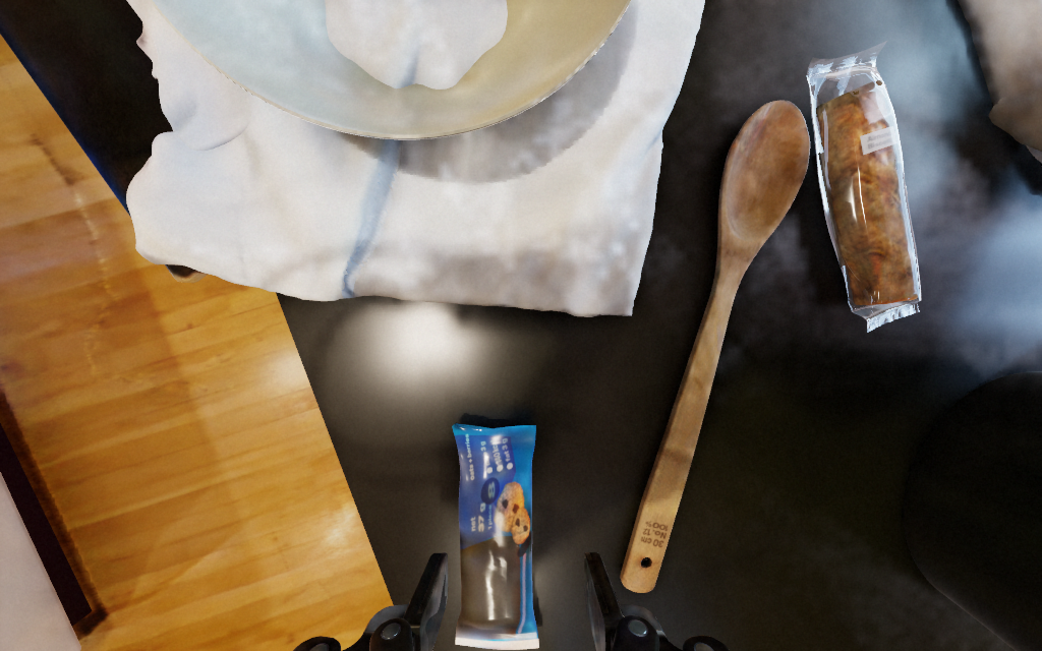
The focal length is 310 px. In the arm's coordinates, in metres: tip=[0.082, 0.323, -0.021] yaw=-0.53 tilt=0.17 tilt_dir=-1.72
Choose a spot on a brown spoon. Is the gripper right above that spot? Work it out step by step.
Brown spoon: pixel (765, 135)
Going straight down, the gripper lands at: (513, 515)
Error right in the image ≈ 0.147 m
Error up in the image ≈ 0.217 m
Image right, in the arm's axes = (cos(yaw), sin(yaw)) = (cos(-0.53), sin(-0.53)) = (0.863, -0.506)
Image up, in the arm's axes = (-sin(yaw), cos(yaw)) = (0.506, 0.863)
Move = error right * image right + error up * image up = 0.147 * (0.863, -0.506) + 0.217 * (0.506, 0.863) = (0.237, 0.113) m
Goal = tip + move = (0.082, 0.323) + (0.237, 0.113) = (0.319, 0.436) m
Length of the move = sqrt(0.237^2 + 0.113^2) = 0.263 m
Lined up (within 0.02 m)? 0.263 >= 0.02, so no
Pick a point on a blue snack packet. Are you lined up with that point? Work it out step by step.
Blue snack packet: pixel (493, 549)
Going straight down, the gripper lands at: (513, 515)
Error right in the image ≈ -0.012 m
Error up in the image ≈ -0.019 m
Image right, in the arm's axes = (cos(yaw), sin(yaw)) = (cos(-0.53), sin(-0.53)) = (0.863, -0.506)
Image up, in the arm's axes = (-sin(yaw), cos(yaw)) = (0.506, 0.863)
Move = error right * image right + error up * image up = -0.012 * (0.863, -0.506) + (-0.019) * (0.506, 0.863) = (-0.020, -0.010) m
Goal = tip + move = (0.082, 0.323) + (-0.020, -0.010) = (0.062, 0.313) m
Length of the move = sqrt((-0.020)^2 + (-0.010)^2) = 0.022 m
Lined up (within 0.02 m)? 0.022 >= 0.02, so no
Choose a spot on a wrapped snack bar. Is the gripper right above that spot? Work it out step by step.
Wrapped snack bar: pixel (852, 154)
Going straight down, the gripper lands at: (513, 515)
Error right in the image ≈ 0.186 m
Error up in the image ≈ 0.202 m
Image right, in the arm's axes = (cos(yaw), sin(yaw)) = (cos(-0.53), sin(-0.53)) = (0.863, -0.506)
Image up, in the arm's axes = (-sin(yaw), cos(yaw)) = (0.506, 0.863)
Move = error right * image right + error up * image up = 0.186 * (0.863, -0.506) + 0.202 * (0.506, 0.863) = (0.263, 0.080) m
Goal = tip + move = (0.082, 0.323) + (0.263, 0.080) = (0.345, 0.403) m
Length of the move = sqrt(0.263^2 + 0.080^2) = 0.275 m
Lined up (within 0.02 m)? 0.275 >= 0.02, so no
